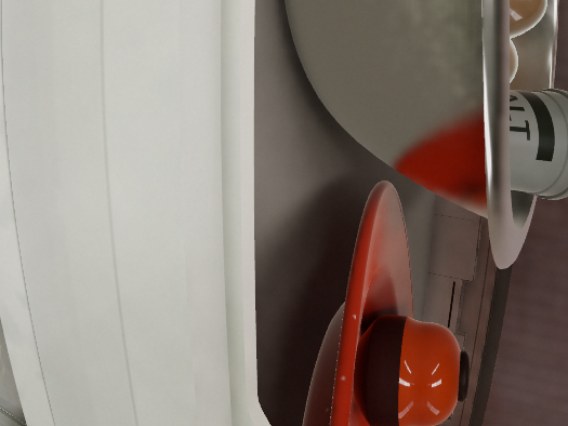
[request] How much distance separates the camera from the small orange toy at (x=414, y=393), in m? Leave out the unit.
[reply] 0.214
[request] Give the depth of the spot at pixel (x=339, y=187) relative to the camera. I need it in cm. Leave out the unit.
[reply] 21.1
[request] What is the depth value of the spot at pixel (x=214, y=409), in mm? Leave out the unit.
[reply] 90
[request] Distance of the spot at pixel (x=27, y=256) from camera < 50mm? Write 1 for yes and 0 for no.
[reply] 0
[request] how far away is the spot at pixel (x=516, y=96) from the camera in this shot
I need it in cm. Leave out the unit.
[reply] 17.0
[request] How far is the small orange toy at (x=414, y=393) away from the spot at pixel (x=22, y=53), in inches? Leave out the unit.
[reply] 7.5
